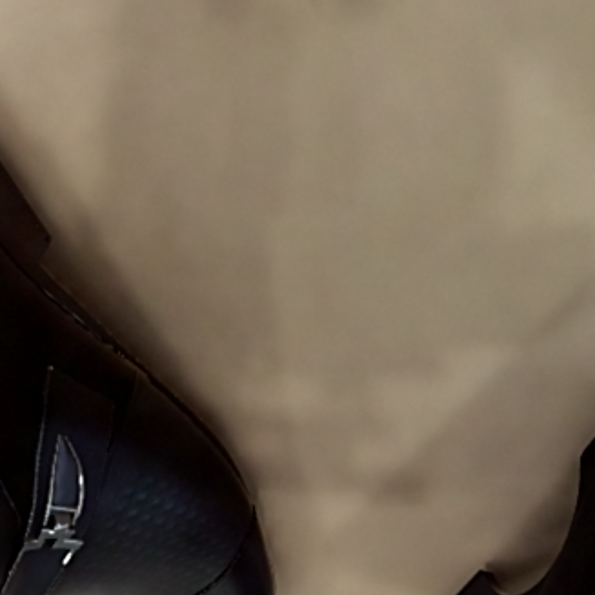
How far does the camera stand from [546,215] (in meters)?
0.18

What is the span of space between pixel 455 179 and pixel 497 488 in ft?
0.41

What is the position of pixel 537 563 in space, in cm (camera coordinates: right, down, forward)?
(10.2, 11.6, 26.3)

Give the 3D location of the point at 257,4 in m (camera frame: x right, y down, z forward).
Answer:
(-0.012, -0.077, 0.166)

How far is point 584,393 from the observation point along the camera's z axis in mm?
213

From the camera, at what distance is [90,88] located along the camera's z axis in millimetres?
185

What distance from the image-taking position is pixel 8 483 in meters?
0.16

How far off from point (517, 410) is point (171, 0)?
172 millimetres

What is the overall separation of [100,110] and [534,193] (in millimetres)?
128

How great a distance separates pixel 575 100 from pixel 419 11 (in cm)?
4.9

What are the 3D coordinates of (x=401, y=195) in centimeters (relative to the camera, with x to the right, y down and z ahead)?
(2.9, -2.9, 18.8)

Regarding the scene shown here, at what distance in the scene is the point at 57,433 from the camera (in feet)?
0.57

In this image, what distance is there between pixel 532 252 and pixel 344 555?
0.524ft

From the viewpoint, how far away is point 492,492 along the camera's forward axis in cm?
24.3

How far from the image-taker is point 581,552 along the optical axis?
202 millimetres

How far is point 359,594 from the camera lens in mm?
289

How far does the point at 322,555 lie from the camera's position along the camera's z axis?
27.7 centimetres
